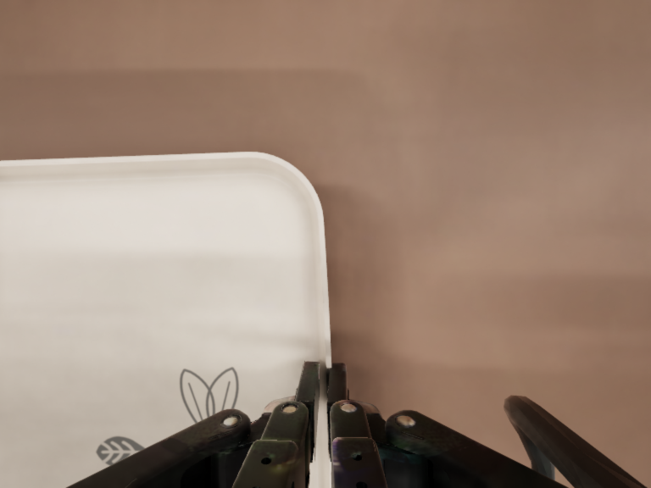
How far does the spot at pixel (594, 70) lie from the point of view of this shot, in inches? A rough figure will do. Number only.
7
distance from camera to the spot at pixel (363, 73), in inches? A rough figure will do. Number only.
7
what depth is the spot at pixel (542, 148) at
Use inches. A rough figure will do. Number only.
7
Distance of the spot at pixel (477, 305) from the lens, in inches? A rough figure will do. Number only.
7
